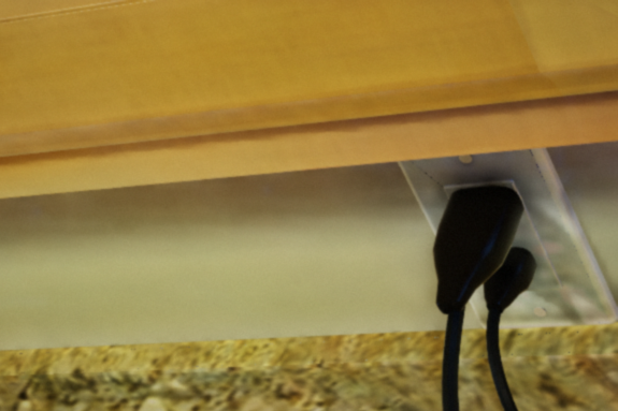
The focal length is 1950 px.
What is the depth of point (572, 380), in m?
0.889
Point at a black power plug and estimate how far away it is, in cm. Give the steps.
Location: (463, 236)
Endpoints: (436, 235), (503, 261)
Size in the image = √((503 − 436)² + (261 − 235)²) = 72 px
Actual size ≈ 3.1 cm
Distance = focal length × actual size / size in the image = 1950 × 3.1 / 72 = 84.0 cm
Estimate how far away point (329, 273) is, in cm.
92.6
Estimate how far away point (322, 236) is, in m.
0.909
